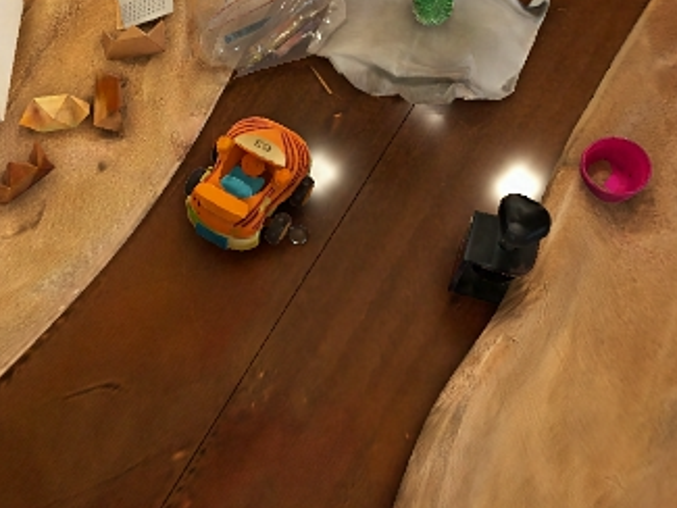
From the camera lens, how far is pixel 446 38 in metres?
0.93

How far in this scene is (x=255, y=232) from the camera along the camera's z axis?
804mm

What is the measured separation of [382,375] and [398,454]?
68mm

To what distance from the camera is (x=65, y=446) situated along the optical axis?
748mm

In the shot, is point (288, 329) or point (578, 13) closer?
point (288, 329)

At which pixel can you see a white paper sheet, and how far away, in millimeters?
[455,55], 925 millimeters

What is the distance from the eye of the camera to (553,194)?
0.87m

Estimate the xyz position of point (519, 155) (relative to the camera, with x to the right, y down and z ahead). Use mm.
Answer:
(165, -90, 895)

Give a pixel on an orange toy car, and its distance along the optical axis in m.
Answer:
(223,211), 0.778 m

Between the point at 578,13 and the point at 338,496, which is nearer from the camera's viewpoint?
the point at 338,496

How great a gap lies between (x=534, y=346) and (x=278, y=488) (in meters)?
0.24

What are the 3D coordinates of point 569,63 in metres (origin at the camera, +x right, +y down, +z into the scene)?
(0.219, -0.182, 0.941)

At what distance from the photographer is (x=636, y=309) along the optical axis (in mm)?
831

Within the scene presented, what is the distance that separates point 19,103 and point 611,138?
53.7 centimetres

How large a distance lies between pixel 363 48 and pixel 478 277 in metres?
0.24

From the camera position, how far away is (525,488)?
761 millimetres

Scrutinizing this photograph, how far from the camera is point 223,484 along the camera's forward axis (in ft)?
2.46

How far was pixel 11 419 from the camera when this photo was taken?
75.3cm

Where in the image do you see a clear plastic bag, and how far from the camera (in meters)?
(244, 3), 0.846 meters

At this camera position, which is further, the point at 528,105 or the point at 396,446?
the point at 528,105
